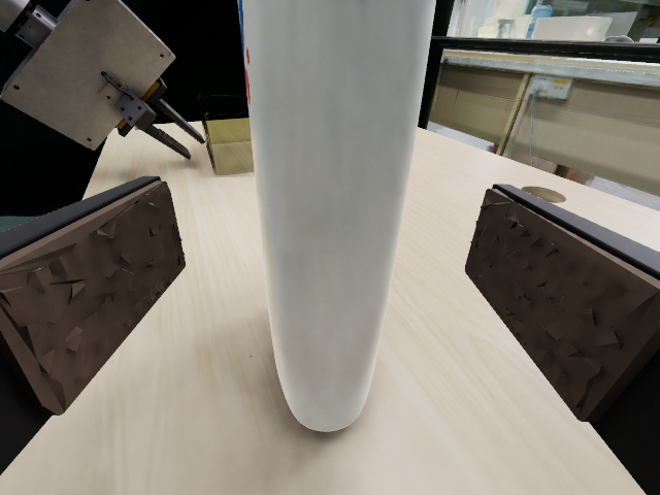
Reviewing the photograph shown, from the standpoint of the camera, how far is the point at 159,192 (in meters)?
0.070

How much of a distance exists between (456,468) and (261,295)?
5.91 inches

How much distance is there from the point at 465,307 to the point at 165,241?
0.201 meters

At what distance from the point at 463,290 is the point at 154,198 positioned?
0.218 meters

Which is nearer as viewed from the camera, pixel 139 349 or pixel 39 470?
pixel 39 470

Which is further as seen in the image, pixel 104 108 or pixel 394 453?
pixel 104 108

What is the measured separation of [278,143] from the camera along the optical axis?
0.228 feet

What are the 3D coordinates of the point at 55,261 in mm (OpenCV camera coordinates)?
(-40, 2, 43)

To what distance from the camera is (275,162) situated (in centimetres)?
7.3

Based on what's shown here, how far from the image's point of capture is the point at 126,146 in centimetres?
48.8

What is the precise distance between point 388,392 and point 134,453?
12.3cm

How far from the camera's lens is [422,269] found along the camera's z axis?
24.7 cm

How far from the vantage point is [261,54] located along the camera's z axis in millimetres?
60

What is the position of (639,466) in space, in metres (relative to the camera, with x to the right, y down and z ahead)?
(0.041, 0.029, 0.039)

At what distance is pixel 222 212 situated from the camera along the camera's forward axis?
1.036 feet

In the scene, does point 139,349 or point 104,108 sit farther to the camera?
point 104,108

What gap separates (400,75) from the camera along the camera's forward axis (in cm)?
6.1

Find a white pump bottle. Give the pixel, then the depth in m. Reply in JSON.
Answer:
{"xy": [319, 86], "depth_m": 0.060}
